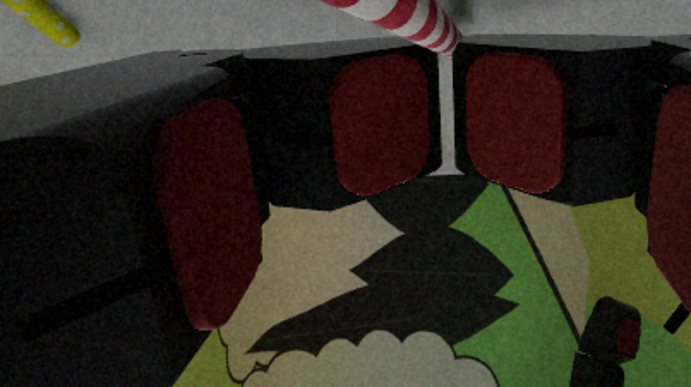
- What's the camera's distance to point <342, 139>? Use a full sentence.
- The photo places point <342, 139> at a depth of 11.5 centimeters.
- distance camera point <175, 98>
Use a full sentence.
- The photo places point <175, 98> at a depth of 7.7 centimeters.
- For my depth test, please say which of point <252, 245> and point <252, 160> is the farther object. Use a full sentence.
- Of the two, point <252, 245> and point <252, 160>, the farther is point <252, 160>.
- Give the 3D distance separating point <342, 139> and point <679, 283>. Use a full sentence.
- The real-world distance between point <342, 139> and point <679, 283> is approximately 7.6 centimeters.
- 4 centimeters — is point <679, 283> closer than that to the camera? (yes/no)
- no
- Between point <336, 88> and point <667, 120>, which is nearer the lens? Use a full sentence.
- Out of point <667, 120> and point <336, 88>, closest to the camera is point <667, 120>.
